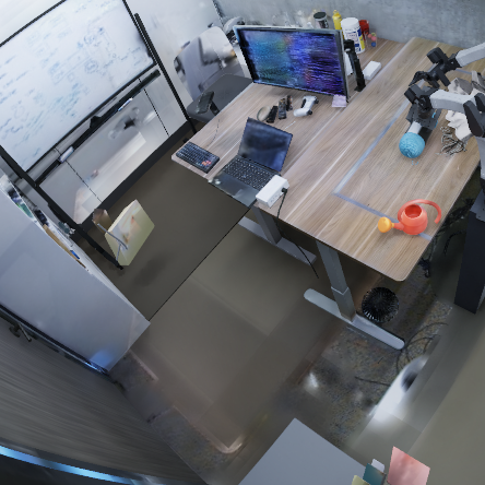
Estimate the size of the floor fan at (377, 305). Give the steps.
Real size ≈ 20.4 cm
Endpoints: (361, 305), (398, 305)
Apparent size = 398 - 361 = 37 px
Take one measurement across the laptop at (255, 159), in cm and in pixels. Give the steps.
Real size ≈ 40.3 cm
Endpoints: (232, 198), (276, 127)
Apparent size = √((276 - 232)² + (198 - 127)²) = 84 px
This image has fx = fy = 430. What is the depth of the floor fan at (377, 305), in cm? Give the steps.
Distance from the camera = focal length × real size / apparent size = 430 × 20.4 / 37 = 237.1 cm
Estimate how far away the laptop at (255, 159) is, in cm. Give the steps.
Distance from the camera = focal length × real size / apparent size = 430 × 40.3 / 84 = 206.3 cm
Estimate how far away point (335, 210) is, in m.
1.729
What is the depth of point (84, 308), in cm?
219.9
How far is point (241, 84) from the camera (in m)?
2.847
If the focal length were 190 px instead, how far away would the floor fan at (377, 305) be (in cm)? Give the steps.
Distance from the camera = focal length × real size / apparent size = 190 × 20.4 / 37 = 104.8 cm
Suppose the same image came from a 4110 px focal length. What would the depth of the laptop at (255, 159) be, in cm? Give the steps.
Distance from the camera = focal length × real size / apparent size = 4110 × 40.3 / 84 = 1971.8 cm
